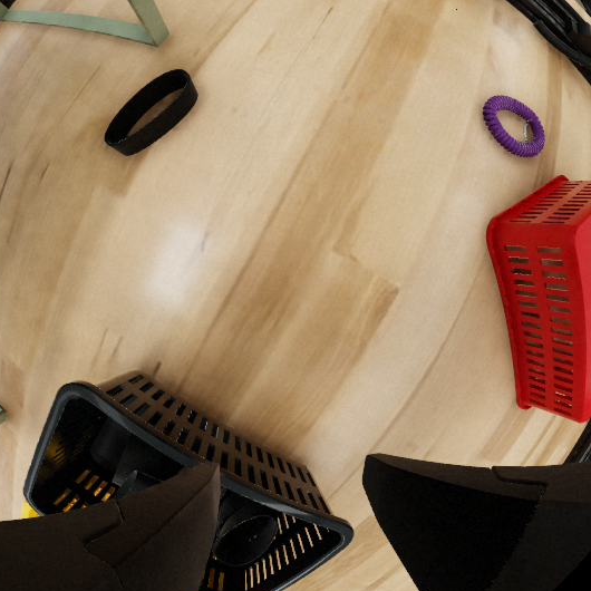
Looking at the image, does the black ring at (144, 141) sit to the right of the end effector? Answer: no
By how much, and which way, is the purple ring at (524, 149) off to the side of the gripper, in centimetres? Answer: Approximately 16.6 centimetres to the right.
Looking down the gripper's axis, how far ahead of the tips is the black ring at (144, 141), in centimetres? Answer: 7.5 centimetres more.
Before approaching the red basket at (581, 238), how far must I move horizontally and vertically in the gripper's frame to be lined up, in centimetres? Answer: Go 14.8 centimetres to the right and 6.7 centimetres up.
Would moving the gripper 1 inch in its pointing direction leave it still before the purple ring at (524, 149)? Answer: yes
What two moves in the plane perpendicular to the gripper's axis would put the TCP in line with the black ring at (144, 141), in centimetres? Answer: Aligning the claw with the black ring at (144, 141) in the gripper frame takes 6.8 centimetres to the left and 12.3 centimetres up.
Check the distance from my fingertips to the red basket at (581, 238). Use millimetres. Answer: 163 millimetres, roughly.
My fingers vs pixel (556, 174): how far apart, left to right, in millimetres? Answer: Best guess: 219 millimetres to the right.
